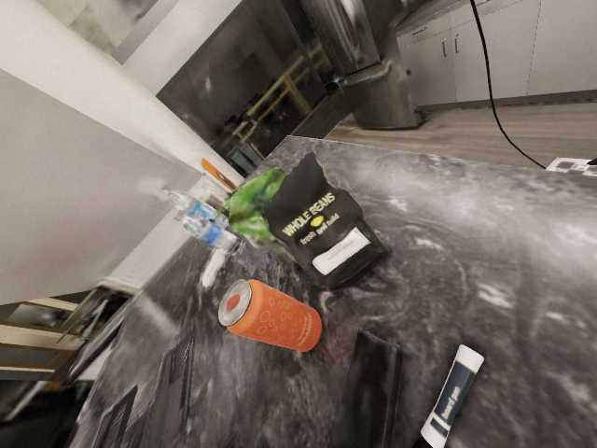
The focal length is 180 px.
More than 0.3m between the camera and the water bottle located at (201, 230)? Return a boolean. true
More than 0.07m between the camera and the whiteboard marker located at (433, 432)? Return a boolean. true
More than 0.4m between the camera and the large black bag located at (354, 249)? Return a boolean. false
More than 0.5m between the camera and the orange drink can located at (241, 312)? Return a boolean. false
